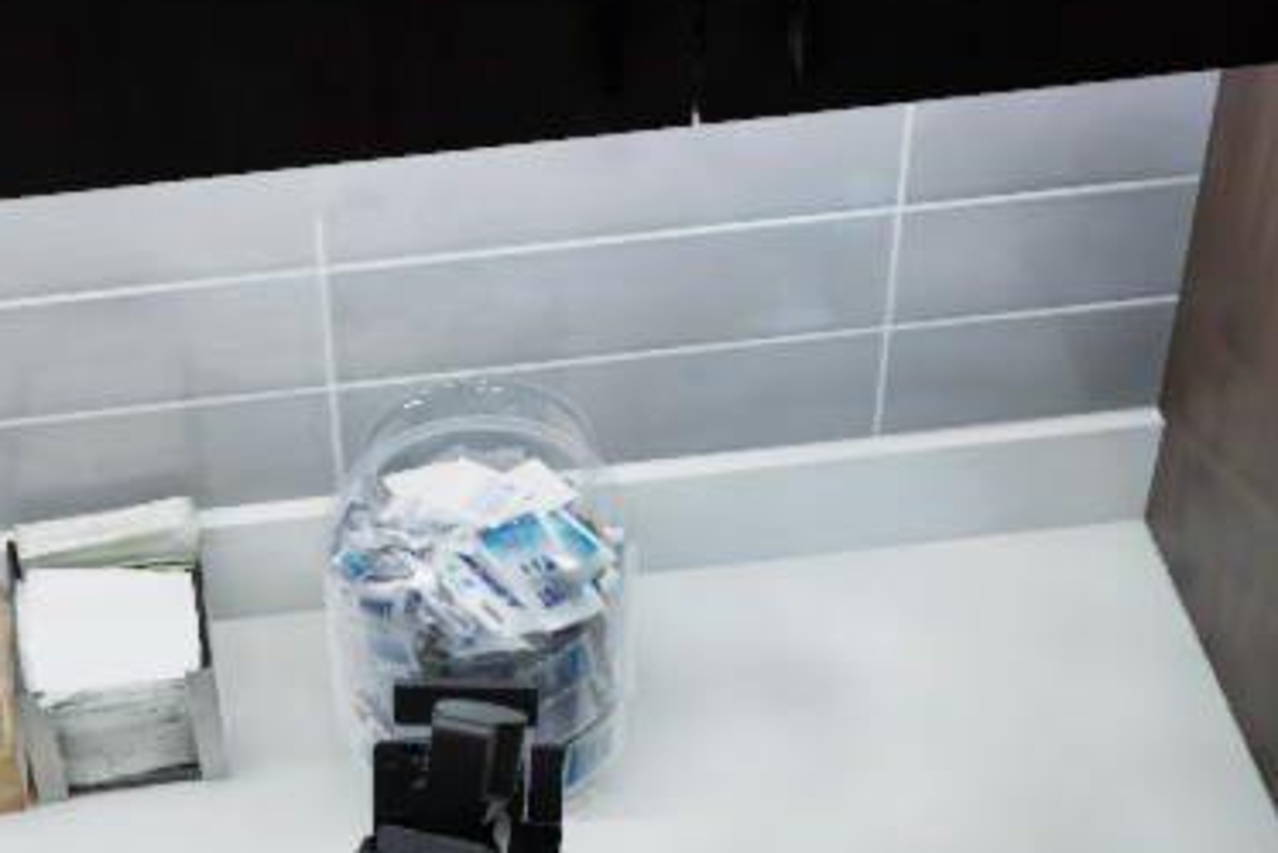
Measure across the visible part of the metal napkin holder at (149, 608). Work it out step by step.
Physical size ≈ 16.2 cm
Opposite edges: (102, 568), (130, 790)
Apparent size = √((130 − 102)² + (790 − 568)²) = 224 px
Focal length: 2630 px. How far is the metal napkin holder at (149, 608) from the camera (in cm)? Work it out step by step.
Distance from the camera = focal length × physical size ÷ apparent size = 2630 × 16.2 ÷ 224 = 190.2 cm
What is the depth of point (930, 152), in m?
1.794
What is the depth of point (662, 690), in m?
1.943
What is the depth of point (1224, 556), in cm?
186.9
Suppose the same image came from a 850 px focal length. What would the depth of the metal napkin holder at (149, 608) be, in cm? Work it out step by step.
Distance from the camera = focal length × physical size ÷ apparent size = 850 × 16.2 ÷ 224 = 61.5 cm
